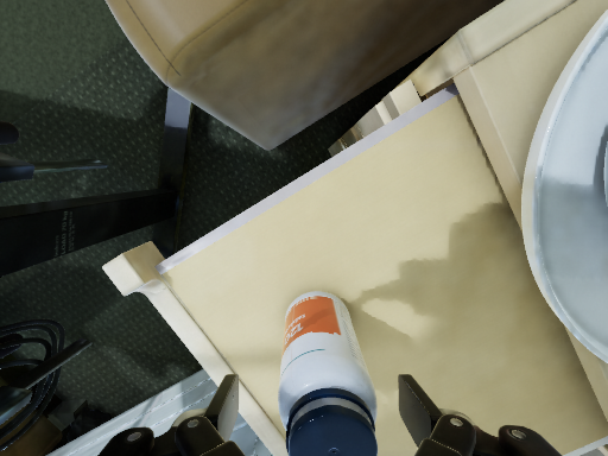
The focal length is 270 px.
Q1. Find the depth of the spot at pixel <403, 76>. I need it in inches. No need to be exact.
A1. 32 in from the camera.

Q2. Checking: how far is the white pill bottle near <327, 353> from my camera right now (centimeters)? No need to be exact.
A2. About 14 cm.

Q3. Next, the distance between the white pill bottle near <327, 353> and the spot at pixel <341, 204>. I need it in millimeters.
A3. About 102 mm.

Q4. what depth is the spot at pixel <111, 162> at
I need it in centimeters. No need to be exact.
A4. I'd say 86 cm.

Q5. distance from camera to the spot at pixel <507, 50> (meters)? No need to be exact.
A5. Approximately 0.14 m.

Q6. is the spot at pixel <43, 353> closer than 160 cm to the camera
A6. Yes

